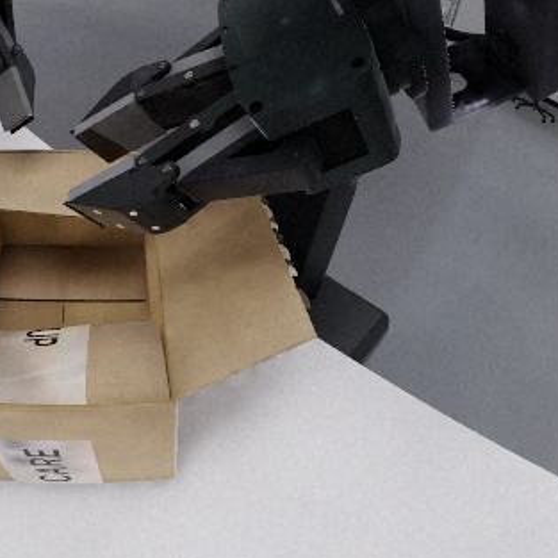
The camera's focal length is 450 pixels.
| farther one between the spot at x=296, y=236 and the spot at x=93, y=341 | spot at x=296, y=236 |
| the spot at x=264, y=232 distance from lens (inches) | 9 |
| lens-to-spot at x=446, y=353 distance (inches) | 60 |
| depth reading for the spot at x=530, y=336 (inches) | 67 |
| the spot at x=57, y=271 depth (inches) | 14 |
